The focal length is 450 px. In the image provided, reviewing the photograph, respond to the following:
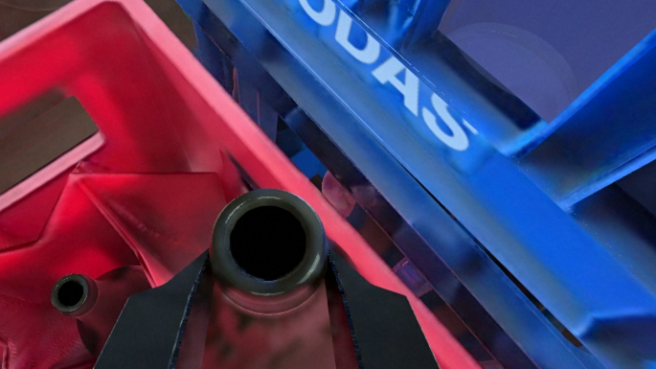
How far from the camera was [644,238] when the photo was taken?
16.9 cm

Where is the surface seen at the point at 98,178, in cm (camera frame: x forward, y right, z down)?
(28.2, -15.5, -0.4)

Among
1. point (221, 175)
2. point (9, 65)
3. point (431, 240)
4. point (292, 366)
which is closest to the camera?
point (292, 366)

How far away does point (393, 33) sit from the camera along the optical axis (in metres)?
0.193

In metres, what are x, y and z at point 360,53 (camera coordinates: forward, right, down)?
(0.233, 0.015, -0.067)

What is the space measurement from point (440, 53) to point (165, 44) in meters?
0.189

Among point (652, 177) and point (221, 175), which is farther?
point (221, 175)

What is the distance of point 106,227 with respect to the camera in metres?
0.339

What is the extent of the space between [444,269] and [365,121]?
10.8 cm

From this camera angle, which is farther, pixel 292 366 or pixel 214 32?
pixel 214 32

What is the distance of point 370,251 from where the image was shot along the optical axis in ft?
0.827

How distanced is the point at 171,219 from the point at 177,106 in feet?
0.378

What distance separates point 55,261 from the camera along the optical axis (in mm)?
319

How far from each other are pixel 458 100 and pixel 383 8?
0.053 m

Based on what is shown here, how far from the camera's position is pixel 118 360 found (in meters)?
0.062

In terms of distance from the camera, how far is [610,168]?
15.4 cm

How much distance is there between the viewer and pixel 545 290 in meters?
0.221

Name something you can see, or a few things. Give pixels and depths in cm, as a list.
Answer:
- blue plastic crate (562, 214): 19.3 cm
